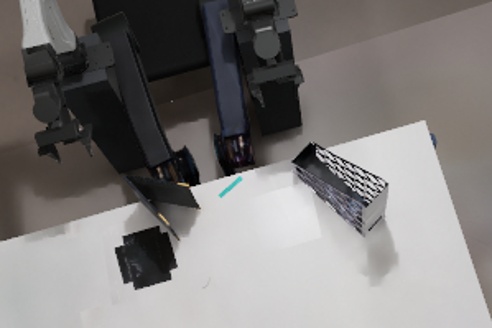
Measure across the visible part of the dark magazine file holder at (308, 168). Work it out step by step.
Real span ≈ 25.7 cm
Opposite edges: (305, 146), (383, 217)
Apparent span = √((383 − 305)² + (217 − 146)²) = 105 px
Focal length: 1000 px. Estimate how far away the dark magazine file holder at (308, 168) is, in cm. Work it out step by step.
Distance = focal length × real span ÷ apparent span = 1000 × 25.7 ÷ 105 = 244.8 cm
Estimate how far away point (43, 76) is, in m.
2.204
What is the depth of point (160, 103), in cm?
341.6
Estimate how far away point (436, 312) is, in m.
2.376
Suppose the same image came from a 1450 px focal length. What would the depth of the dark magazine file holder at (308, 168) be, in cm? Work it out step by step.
Distance = focal length × real span ÷ apparent span = 1450 × 25.7 ÷ 105 = 354.9 cm
